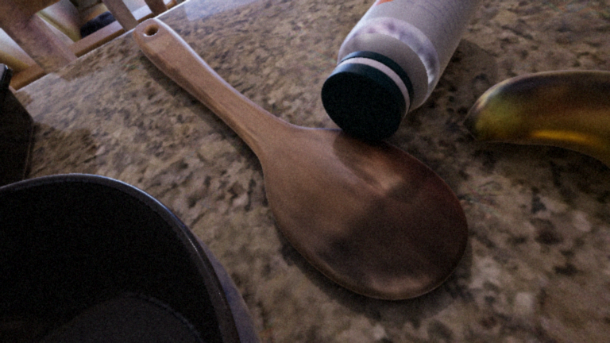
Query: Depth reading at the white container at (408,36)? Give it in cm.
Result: 12.5 centimetres.
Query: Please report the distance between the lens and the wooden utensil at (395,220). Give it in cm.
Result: 12.2 centimetres.
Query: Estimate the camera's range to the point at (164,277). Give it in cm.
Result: 13.1 centimetres.
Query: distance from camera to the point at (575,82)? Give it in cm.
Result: 11.5 centimetres.
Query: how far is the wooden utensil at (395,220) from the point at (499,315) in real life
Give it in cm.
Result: 4.8 centimetres.
